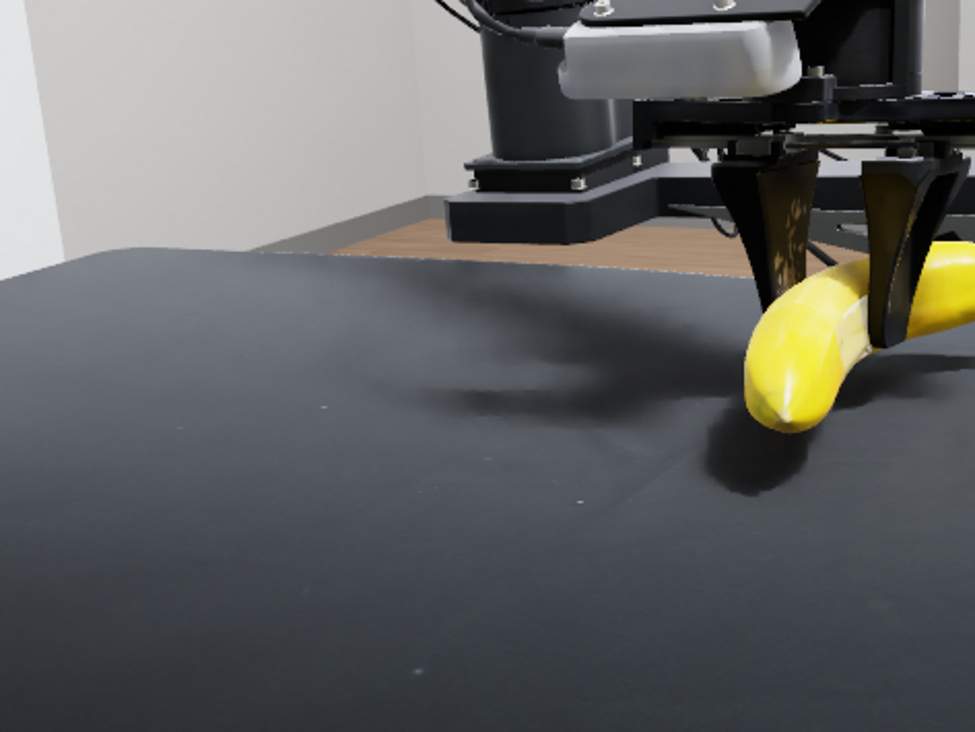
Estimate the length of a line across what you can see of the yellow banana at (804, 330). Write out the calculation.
Real span: about 3.5 cm
Edges: (772, 305), (850, 368)
Span in the image = sqrt((850 - 772)^2 + (368 - 305)^2) = 100 px
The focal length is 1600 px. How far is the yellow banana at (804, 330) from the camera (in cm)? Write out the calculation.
Depth = focal length * real span / span in the image = 1600 * 3.5 / 100 = 56.0 cm
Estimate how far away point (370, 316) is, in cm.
82.4
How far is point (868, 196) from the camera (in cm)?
56.6
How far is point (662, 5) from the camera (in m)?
0.534
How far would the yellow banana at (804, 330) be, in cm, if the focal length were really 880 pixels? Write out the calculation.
Depth = focal length * real span / span in the image = 880 * 3.5 / 100 = 30.8 cm
